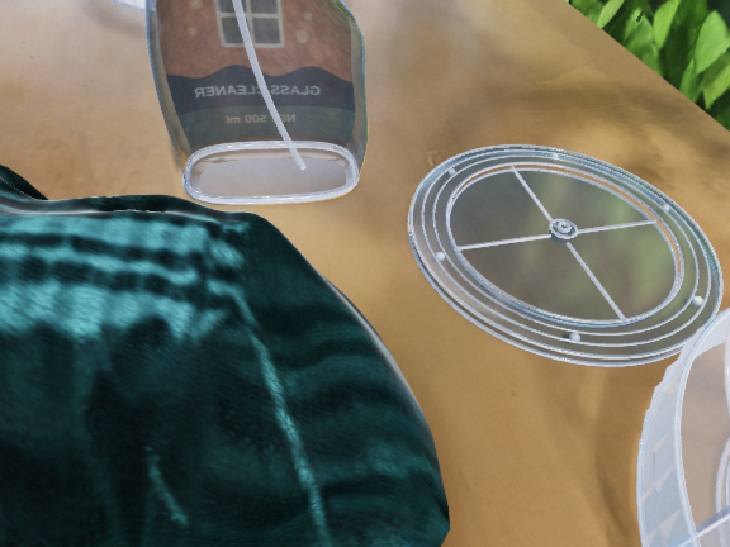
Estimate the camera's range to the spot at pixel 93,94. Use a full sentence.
Measured from the camera, the spot at pixel 93,94 is 346 millimeters away.
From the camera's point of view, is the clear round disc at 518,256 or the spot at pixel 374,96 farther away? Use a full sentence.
Comparing the clear round disc at 518,256 and the spot at pixel 374,96, the more distant object is the spot at pixel 374,96.
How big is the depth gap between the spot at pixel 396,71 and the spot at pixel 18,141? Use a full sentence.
The additional distance from the camera to the spot at pixel 396,71, beyond the spot at pixel 18,141, is 93 millimeters.
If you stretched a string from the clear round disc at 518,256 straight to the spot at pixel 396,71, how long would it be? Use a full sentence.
The Euclidean distance from the clear round disc at 518,256 to the spot at pixel 396,71 measures 215 millimeters.
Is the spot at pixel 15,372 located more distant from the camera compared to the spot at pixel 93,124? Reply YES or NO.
NO
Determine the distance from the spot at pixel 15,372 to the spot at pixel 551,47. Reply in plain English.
Straight-line distance, the spot at pixel 15,372 to the spot at pixel 551,47: 469 millimeters.
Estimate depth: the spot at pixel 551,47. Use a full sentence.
The spot at pixel 551,47 has a depth from the camera of 454 millimeters.
